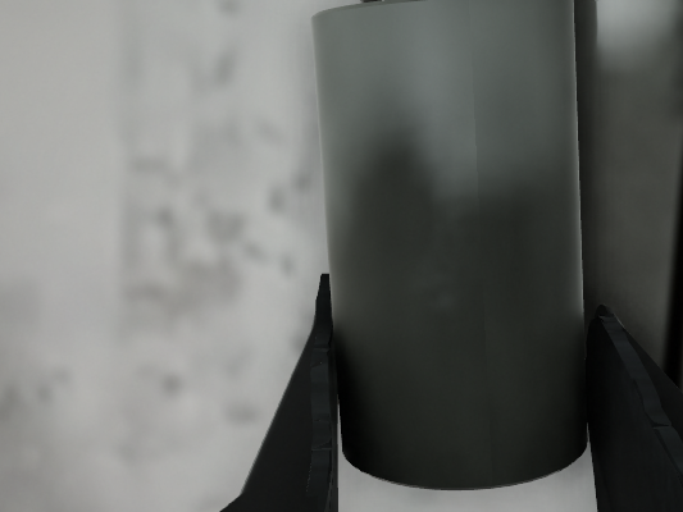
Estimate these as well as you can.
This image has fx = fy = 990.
From where this photo was taken, how far away is the surface at 652,408 (inches)? Number only.

2.7

Please estimate how far the surface at 247,351 lies from the surface at 191,412. Report lengths in inches. Number only.

0.4

Estimate the camera's range to the surface at 269,149. Report lengths in inches. Number only.

3.9

Find the distance between the surface at 306,490 and the camera. Report lengths in inches. Number only.

2.5

